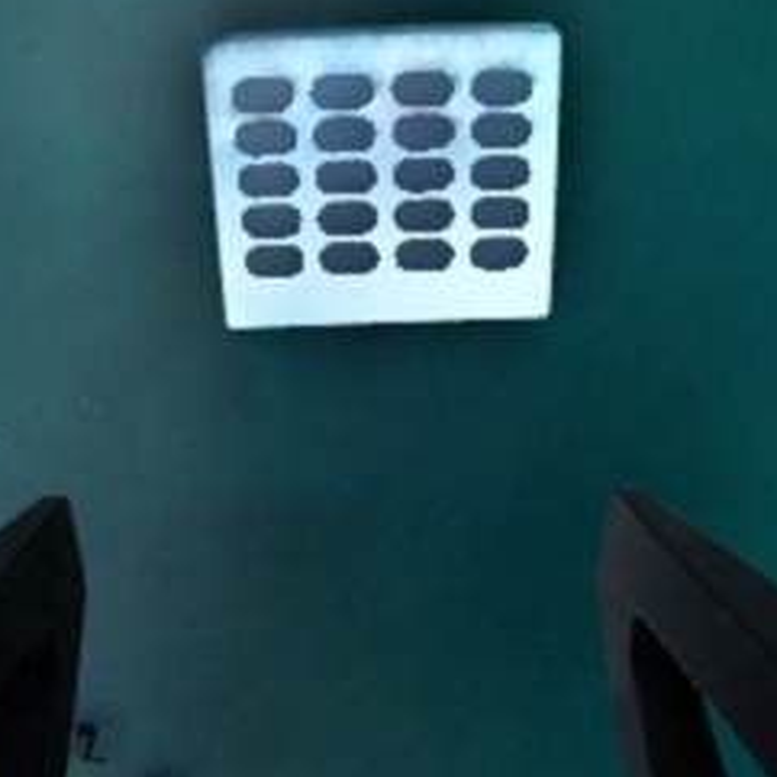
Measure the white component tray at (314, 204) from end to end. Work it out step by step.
Real size ≈ 4.4 cm
Opposite edges: (213, 179), (557, 167)
Size in pixels = sqrt((557 - 213)^2 + (179 - 167)^2) = 344 px
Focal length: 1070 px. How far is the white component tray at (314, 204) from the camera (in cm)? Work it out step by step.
Depth = focal length * real size / size in pixels = 1070 * 4.4 / 344 = 13.7 cm
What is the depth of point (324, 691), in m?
0.194
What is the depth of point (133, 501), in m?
0.172
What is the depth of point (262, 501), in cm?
17.1
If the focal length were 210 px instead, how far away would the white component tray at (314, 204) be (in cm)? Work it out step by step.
Depth = focal length * real size / size in pixels = 210 * 4.4 / 344 = 2.7 cm
